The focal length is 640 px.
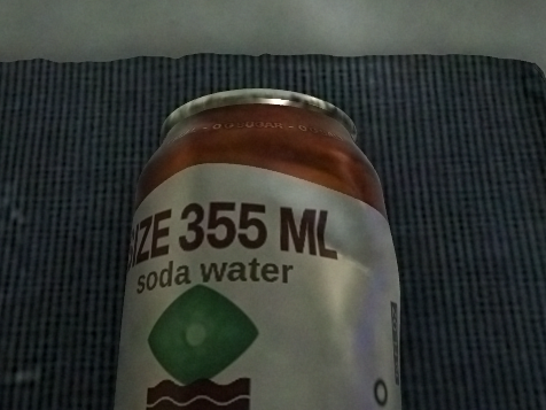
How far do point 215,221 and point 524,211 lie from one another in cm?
11.6

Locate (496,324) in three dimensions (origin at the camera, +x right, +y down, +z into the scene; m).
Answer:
(0.066, 0.035, 0.194)

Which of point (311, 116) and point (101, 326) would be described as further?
point (101, 326)

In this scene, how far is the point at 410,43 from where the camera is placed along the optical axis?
0.233 meters

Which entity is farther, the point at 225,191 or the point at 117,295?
the point at 117,295

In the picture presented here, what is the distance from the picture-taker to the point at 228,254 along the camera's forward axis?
13.4cm

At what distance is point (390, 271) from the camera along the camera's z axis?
0.486 ft

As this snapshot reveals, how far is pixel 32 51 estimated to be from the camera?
22.8cm

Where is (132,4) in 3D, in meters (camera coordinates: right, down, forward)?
(-0.053, -0.075, 0.237)

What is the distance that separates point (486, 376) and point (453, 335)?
14 mm

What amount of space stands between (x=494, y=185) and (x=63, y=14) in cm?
16.5

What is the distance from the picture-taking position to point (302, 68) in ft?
0.733

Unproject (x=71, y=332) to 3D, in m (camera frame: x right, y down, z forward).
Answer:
(-0.059, 0.037, 0.189)

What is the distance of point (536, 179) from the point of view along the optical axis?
21.1cm

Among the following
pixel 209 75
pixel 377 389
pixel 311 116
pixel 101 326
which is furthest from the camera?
pixel 209 75

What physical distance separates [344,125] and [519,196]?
0.078m

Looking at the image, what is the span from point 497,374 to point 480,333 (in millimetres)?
12

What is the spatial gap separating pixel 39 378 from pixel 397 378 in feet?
0.341

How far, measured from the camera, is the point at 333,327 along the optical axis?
13.1cm

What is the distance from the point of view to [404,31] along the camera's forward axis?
0.770ft

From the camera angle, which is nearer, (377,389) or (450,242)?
(377,389)

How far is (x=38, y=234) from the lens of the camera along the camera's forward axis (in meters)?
0.200

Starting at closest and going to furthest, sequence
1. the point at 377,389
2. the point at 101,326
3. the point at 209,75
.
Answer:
1. the point at 377,389
2. the point at 101,326
3. the point at 209,75
